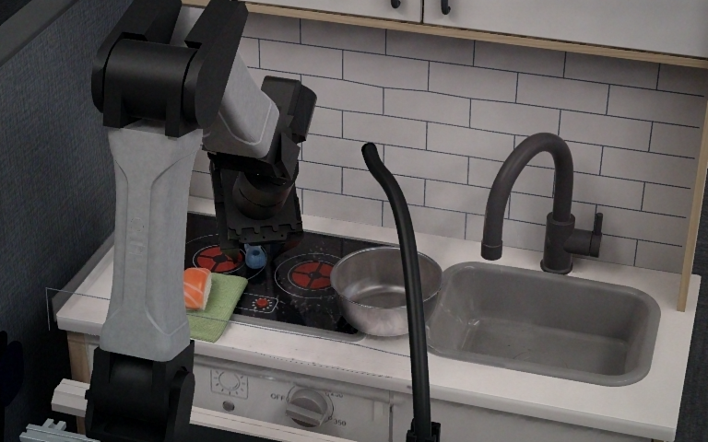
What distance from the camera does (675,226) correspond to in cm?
161.5

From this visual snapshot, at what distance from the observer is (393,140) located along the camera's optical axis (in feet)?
5.46

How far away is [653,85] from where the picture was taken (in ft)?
5.05

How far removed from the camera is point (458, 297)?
164.6 cm

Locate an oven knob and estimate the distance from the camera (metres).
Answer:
(309, 410), 1.525 metres

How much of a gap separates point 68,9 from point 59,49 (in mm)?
48

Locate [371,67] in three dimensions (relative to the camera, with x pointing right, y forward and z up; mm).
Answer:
(19, 1624, 171)

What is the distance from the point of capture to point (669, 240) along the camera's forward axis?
1.63 metres

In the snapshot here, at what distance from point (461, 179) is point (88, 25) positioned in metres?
0.48

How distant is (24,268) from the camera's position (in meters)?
1.66

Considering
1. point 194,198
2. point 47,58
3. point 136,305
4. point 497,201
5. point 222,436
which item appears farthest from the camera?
point 194,198

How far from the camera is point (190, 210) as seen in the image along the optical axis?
1.76 metres

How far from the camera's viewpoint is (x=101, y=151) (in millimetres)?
1813

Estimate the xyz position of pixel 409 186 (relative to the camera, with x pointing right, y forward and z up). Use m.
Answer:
(0.065, 1.688, 0.040)

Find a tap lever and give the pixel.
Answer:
(596,237)

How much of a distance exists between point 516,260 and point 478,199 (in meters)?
0.08

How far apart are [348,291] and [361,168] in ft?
0.58

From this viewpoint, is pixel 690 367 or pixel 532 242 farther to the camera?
pixel 690 367

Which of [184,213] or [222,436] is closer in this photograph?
[184,213]
